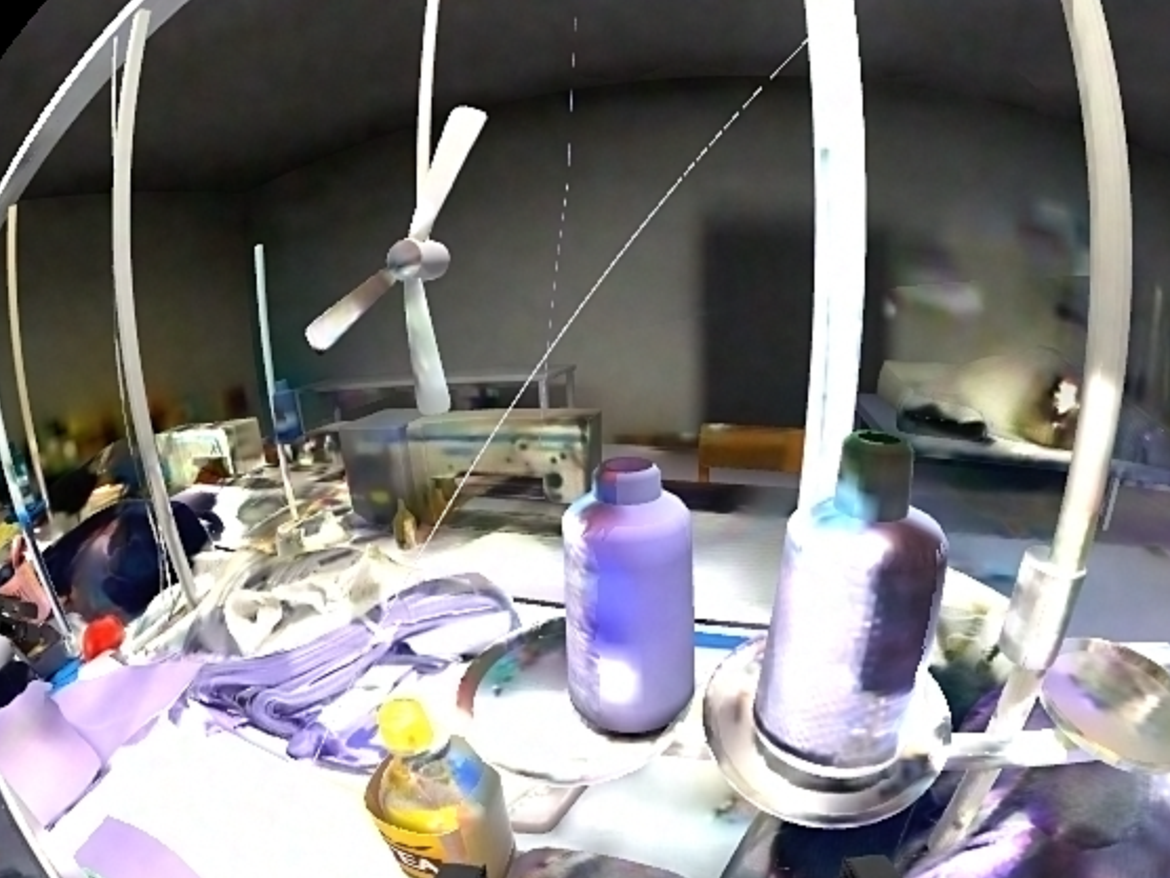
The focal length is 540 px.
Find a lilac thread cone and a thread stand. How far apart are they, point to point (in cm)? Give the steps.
Lilac thread cone: at (607, 622), depth ~ 21.3 cm
Thread stand: at (1139, 729), depth ~ 19.5 cm
Difference across the image ~ 30.2 cm
Depth difference = 21.3 - 19.5 = 1.8 cm
Straight-line distance = sqrt(difference across the image**2 + depth difference**2) = sqrt(30.2**2 + 1.8**2) = 30.3 cm
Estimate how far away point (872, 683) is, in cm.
18.0
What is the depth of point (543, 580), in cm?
87.7
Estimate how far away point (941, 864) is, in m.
0.25
